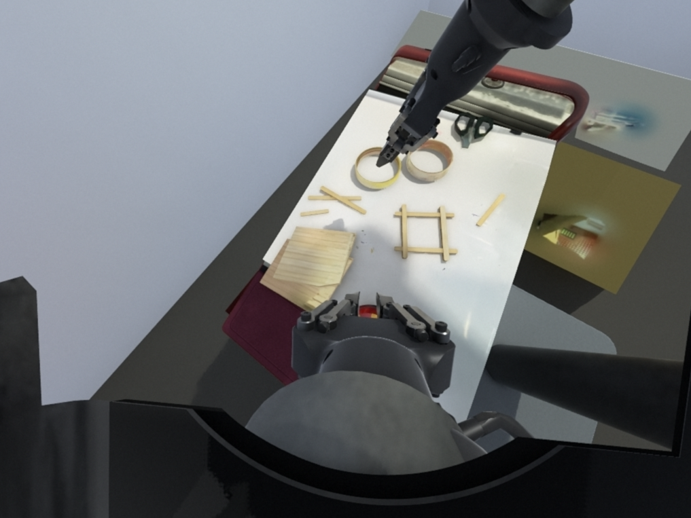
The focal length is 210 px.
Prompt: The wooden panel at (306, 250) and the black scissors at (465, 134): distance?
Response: My estimate is 0.428m.

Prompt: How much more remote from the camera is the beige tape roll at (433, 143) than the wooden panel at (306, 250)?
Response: Around 0.065m, I think.

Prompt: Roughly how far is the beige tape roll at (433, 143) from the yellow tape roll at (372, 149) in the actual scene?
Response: My estimate is 0.129m.

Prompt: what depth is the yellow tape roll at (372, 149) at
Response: 0.453m, roughly.

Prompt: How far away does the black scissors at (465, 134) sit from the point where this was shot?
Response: It's about 0.457m away.

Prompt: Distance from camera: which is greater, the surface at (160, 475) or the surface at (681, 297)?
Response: It would be the surface at (681, 297).

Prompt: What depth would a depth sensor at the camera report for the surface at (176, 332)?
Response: Around 1.069m.

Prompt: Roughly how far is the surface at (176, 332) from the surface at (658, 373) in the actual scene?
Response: My estimate is 1.546m.

